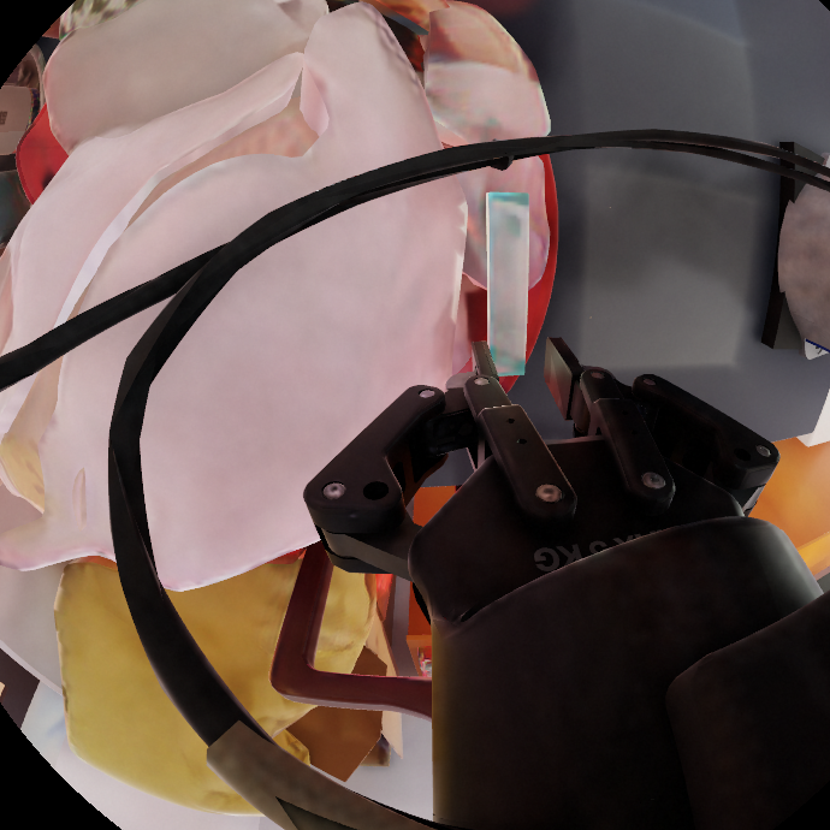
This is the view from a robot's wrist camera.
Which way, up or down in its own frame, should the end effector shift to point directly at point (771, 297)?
Up.

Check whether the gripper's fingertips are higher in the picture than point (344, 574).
Yes.

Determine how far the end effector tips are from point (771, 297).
Approx. 9.6 inches.

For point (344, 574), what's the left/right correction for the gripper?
5.8 inches left.

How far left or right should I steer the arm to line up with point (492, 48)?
0.4 inches left.

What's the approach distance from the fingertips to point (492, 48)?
Approx. 0.8 inches.

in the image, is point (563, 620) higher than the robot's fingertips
No.

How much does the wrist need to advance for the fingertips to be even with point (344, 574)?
Approx. 3.0 inches.

